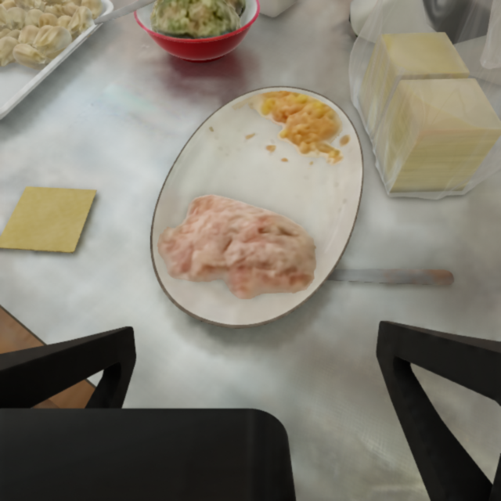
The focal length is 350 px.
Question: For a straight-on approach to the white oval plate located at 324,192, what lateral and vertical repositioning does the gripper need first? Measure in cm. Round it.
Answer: Roughly 8 centimeters to the right and 2 centimeters up.

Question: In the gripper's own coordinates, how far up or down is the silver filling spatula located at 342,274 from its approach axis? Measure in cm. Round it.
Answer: For the arm to point straight at the silver filling spatula located at 342,274, its up/down shift in the gripper frame is 5 centimeters down.

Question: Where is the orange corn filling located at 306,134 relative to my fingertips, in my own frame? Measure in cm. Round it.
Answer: It needs 6 centimeters to the right, 8 centimeters up and 33 centimeters forward.

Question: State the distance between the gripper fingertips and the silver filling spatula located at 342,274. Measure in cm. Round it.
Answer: Around 23 centimeters, I'd say.

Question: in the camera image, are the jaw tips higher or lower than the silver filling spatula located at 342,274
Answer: In the camera image, the jaw tips appear lower than the silver filling spatula located at 342,274.

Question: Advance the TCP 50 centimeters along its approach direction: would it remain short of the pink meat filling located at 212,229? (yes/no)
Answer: no

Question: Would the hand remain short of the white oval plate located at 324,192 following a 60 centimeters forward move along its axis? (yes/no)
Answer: no

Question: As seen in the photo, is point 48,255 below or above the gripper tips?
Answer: Point 48,255 appears above the gripper tips in the photo.

